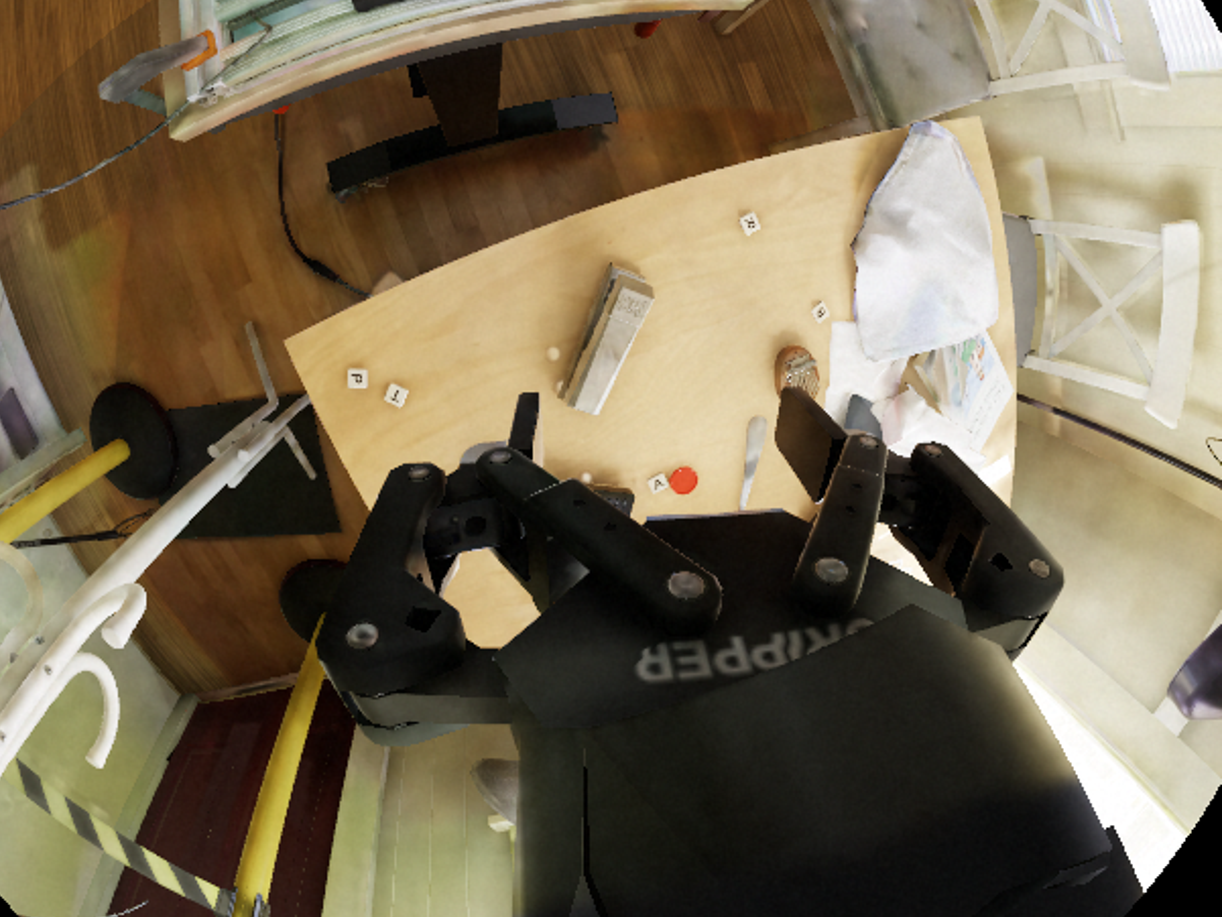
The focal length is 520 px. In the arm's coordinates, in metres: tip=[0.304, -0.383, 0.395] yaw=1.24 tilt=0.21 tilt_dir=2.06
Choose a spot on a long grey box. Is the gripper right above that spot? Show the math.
Long grey box: at (600, 356)
Where the gripper would land: (554, 307)
Error right in the image ≈ 0.034 m
Error up in the image ≈ -0.038 m
Image right, in the arm's axes = (cos(yaw), sin(yaw)) = (cos(1.24), sin(1.24)) = (0.325, 0.946)
Image up, in the arm's axes = (-sin(yaw), cos(yaw)) = (-0.946, 0.325)
Move = error right × image right + error up × image up = 0.034 × (0.325, 0.946) + (-0.038) × (-0.946, 0.325) = (0.047, 0.020) m
Target = tip + move = (0.304, -0.383) + (0.047, 0.020) = (0.351, -0.363) m
Distance to move = √(0.047² + 0.020²) = 0.051 m
Lined up (within 0.02 m)? 0.051 ≥ 0.02, so no
